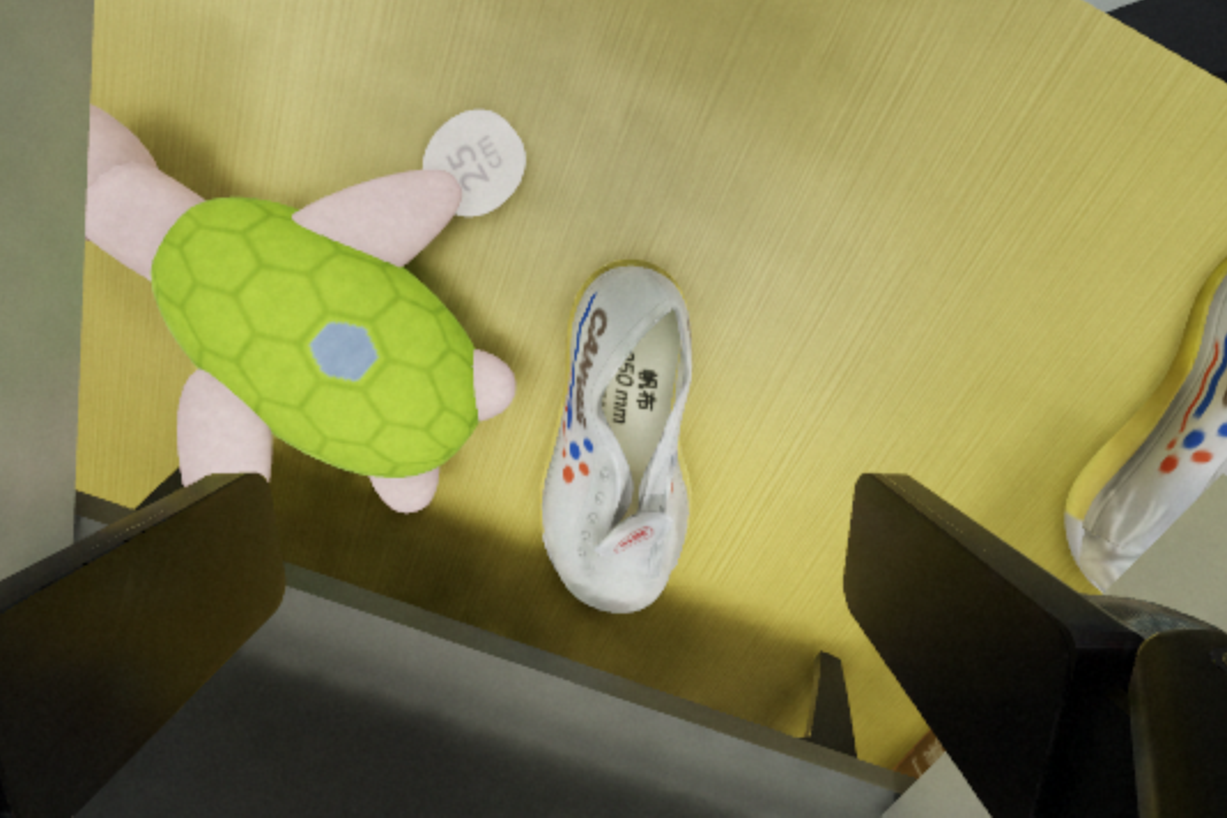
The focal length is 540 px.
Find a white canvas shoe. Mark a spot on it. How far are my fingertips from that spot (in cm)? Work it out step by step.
Where the fingertips would meet: pixel (569, 499), depth ≈ 9.3 cm
White canvas shoe: pixel (584, 518), depth ≈ 32.7 cm
Forward = object depth - fingertip depth = 32.7 - 9.3 = 23.4 cm
Right of the fingertips ≈ -1.0 cm
Down from the fingertips ≈ 5.3 cm
Distance = sqrt(forward^2 + right^2 + down^2) = sqrt(23.4^2 + (-1.0)^2 + 5.3^2) = 24.0 cm
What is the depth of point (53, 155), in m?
0.184
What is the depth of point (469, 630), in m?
0.288
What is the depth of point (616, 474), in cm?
29.4
